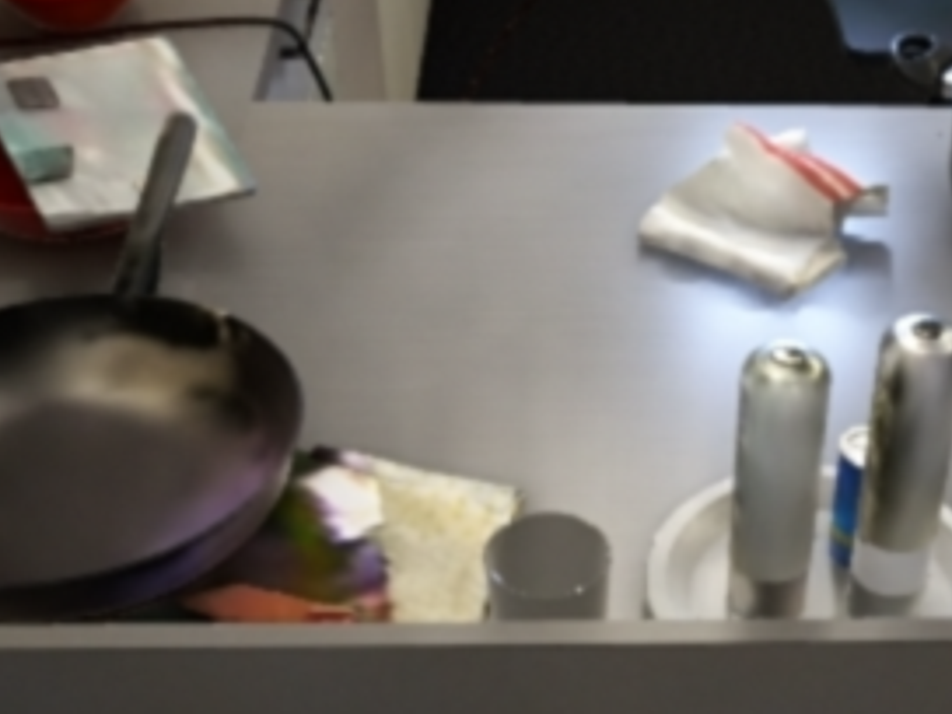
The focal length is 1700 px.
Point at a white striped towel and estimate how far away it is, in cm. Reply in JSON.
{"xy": [740, 204], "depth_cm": 141.8}
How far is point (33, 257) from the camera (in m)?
1.360
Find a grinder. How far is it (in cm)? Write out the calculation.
Pixel: (897, 575)
Edge pixels: (851, 573), (926, 583)
Size in pixels = sqrt((926 - 851)**2 + (583 - 573)**2) = 76 px
Actual size ~ 4.7 cm
Distance from the camera = focal length * actual size / size in pixels = 1700 * 4.7 / 76 = 105.1 cm
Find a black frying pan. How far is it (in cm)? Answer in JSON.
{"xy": [124, 484], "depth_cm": 115.1}
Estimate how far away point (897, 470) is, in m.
0.984
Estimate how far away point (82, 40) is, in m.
1.631
